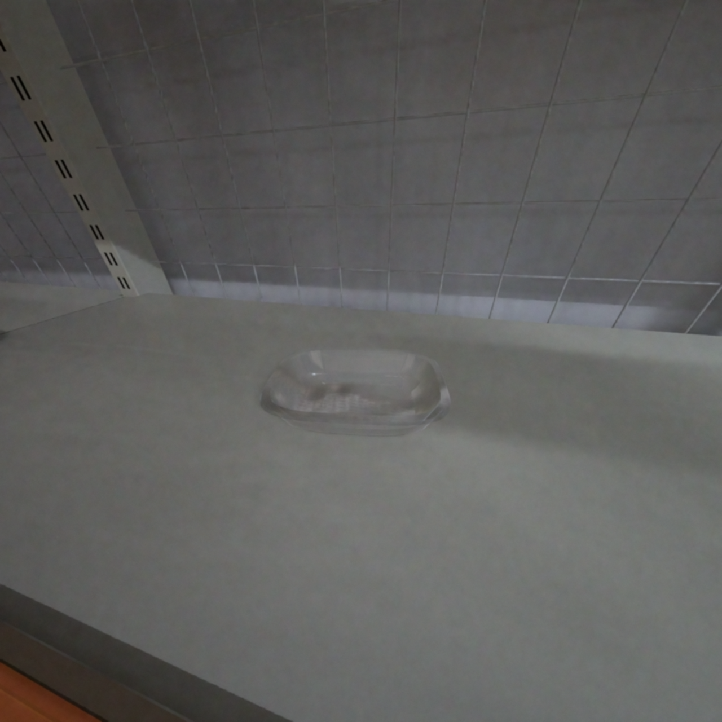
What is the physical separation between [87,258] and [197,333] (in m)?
0.353

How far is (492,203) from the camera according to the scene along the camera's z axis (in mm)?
236

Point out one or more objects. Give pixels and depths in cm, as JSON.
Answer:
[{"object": "small clear dish", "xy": [412, 397], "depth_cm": 15.9}]

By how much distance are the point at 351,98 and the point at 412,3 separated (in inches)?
3.06

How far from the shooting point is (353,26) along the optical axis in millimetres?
226

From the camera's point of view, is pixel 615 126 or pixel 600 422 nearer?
pixel 600 422

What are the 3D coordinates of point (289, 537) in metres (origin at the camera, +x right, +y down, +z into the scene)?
(-0.028, 0.069, 0.096)

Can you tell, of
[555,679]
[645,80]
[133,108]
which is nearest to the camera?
[555,679]

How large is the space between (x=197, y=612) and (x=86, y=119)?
19.93 inches

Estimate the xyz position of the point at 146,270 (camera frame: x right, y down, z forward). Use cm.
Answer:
(-32.6, -13.8, 37.6)

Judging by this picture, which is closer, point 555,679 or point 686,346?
point 555,679

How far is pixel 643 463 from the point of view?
0.397 feet

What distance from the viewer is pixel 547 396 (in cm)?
16.3

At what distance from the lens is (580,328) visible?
250mm

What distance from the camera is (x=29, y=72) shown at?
0.249 meters

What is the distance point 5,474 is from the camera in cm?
12.1

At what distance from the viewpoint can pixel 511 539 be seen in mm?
94

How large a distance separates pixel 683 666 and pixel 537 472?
59 millimetres
